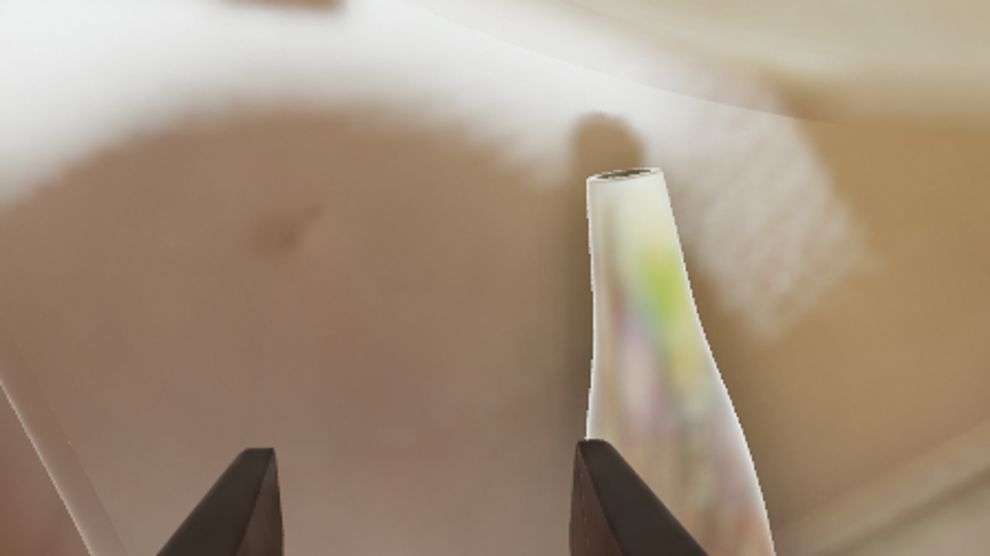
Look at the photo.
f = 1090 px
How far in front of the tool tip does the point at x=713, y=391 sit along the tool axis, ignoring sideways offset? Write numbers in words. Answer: Forty-eight millimetres.
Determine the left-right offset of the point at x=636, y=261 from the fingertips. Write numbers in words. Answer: Right by thirty-two millimetres.
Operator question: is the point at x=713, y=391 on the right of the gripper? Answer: Yes.
